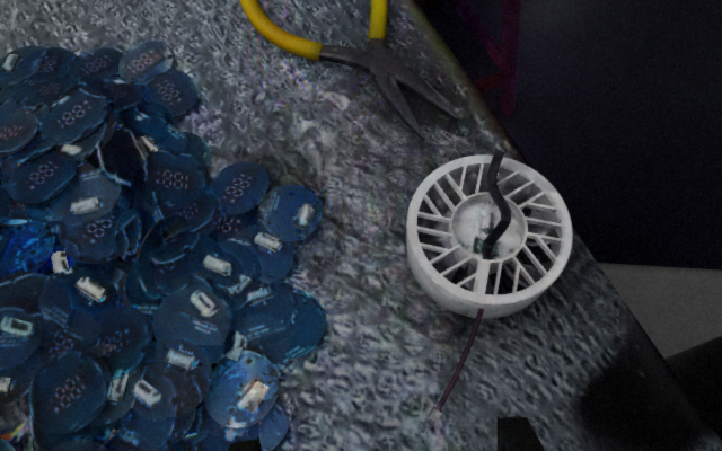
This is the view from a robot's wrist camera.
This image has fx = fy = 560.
Is the yellow handled pliers at 389,65 higher or lower than the gripper's aim point in the wrist camera, and by what distance? In inches, please. Tell me briefly.
I'd say 4.0 in up.
Is the white fan housing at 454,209 higher or lower than the gripper's aim point in the wrist camera, and by what distance? In inches, please. Tell me briefly.
I'd say 1.6 in up.
Is the spot at pixel 240,246 higher or lower than the gripper's aim point in the wrist camera, and by what distance? In inches, please. Tell me briefly.
I'd say 0.8 in up.
Need to know: does aligning with the spot at pixel 324,426 require a leftward move of the jaws?
Yep.
Tell me the sideways distance I'd have to cover to line up with the yellow handled pliers at 389,65. In inches, please. Tell me briefly.
Estimate: 0.8 in right.
Should the end effector go left or right so it's aligned with the white fan housing? Tell me briefly.
Easy: right.
Tell me which way, left or right, the TCP should go for the spot at pixel 307,337. Tell me briefly.
The spot at pixel 307,337? left.
